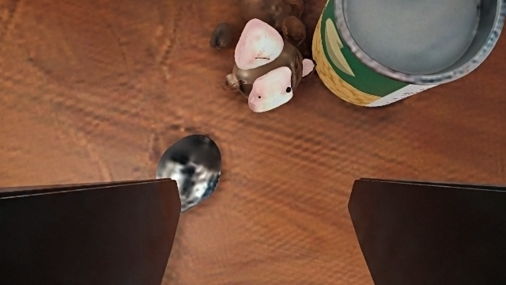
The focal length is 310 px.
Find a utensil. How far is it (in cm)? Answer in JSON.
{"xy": [196, 180], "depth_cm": 15.9}
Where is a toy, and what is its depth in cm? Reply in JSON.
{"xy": [282, 71], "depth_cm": 13.9}
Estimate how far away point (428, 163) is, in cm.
17.0
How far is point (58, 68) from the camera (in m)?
0.176
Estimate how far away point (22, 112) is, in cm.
17.5
